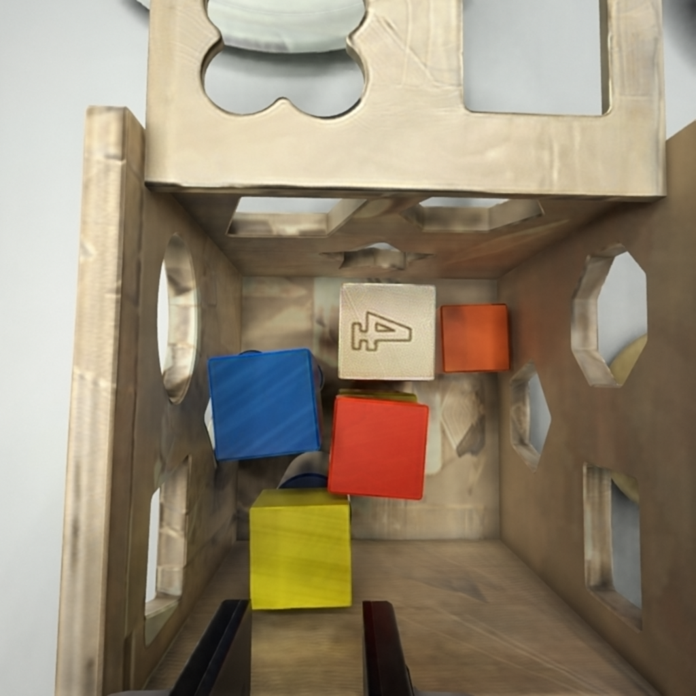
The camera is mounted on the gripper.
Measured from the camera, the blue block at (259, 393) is 14 centimetres away.
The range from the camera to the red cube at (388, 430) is 15 centimetres.
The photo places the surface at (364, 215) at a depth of 15 centimetres.
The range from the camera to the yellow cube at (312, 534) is 15 centimetres.
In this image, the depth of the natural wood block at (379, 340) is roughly 16 centimetres.
